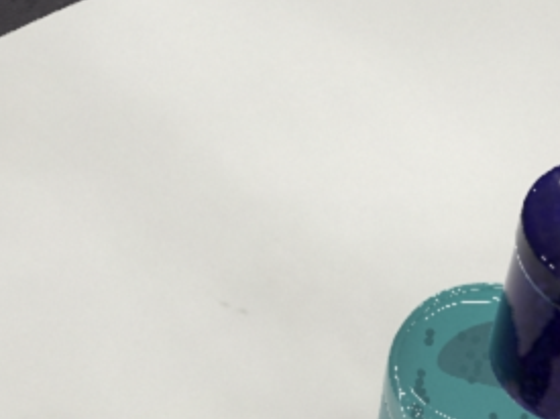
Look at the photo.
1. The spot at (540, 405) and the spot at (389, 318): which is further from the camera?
It's the spot at (389, 318).
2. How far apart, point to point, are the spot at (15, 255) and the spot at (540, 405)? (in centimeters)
My estimate is 27.1 centimeters.
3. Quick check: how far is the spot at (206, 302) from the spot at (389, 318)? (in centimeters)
approx 6.6 centimeters
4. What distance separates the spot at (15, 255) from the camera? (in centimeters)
That's 35.1 centimeters.
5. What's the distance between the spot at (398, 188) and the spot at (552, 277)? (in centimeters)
27.0 centimeters
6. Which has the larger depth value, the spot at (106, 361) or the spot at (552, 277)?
The spot at (106, 361) is more distant.
